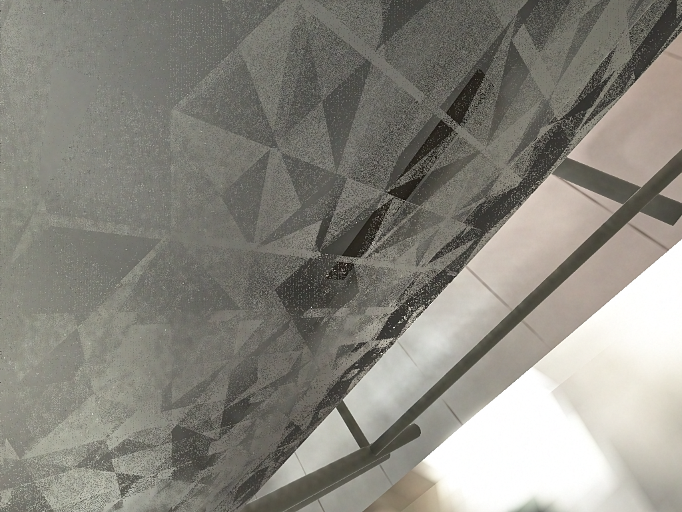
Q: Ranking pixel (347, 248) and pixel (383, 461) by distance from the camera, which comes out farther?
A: Pixel (383, 461)
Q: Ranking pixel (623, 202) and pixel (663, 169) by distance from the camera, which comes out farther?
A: Pixel (623, 202)
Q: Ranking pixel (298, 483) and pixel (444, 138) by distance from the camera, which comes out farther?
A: Pixel (298, 483)
